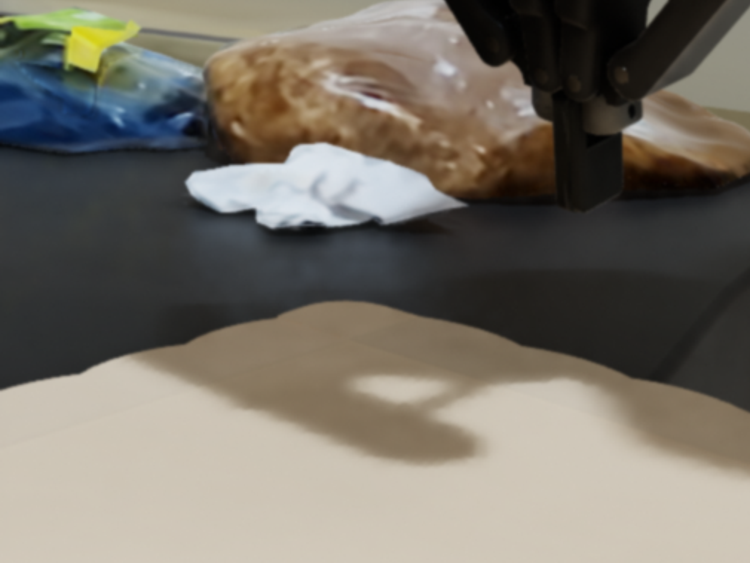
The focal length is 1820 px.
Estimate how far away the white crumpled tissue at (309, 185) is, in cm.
75.7
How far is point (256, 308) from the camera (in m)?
0.63
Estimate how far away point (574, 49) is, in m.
0.53
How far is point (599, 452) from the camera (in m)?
0.51
